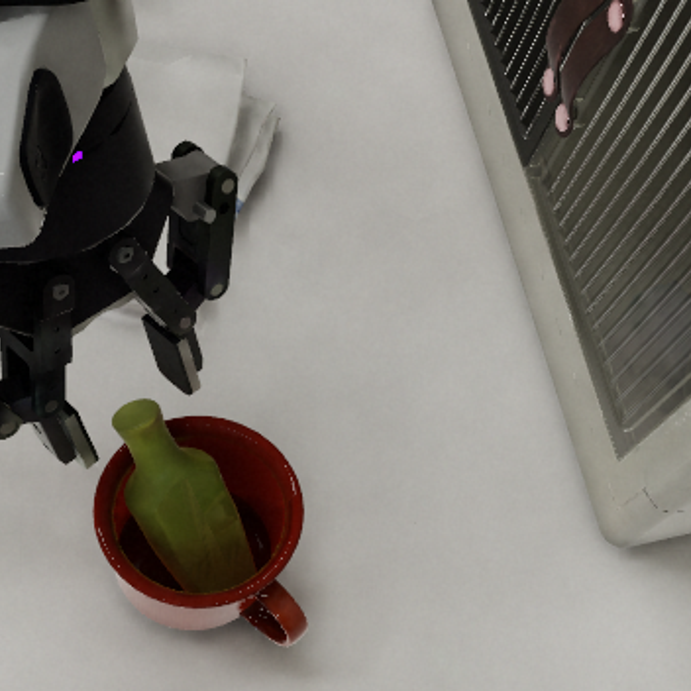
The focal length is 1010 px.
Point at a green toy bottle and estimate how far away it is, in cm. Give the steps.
Position in the image: (175, 489)
Opposite edges: (134, 518), (220, 475)
Span in pixels = sqrt((220 - 134)^2 + (518 - 475)^2) = 96 px
Real span ≈ 4.2 cm
Depth = focal length * real span / span in pixels = 1010 * 4.2 / 96 = 44.2 cm
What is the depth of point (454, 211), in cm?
65.6
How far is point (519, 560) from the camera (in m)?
0.583
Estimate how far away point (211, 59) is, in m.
0.603
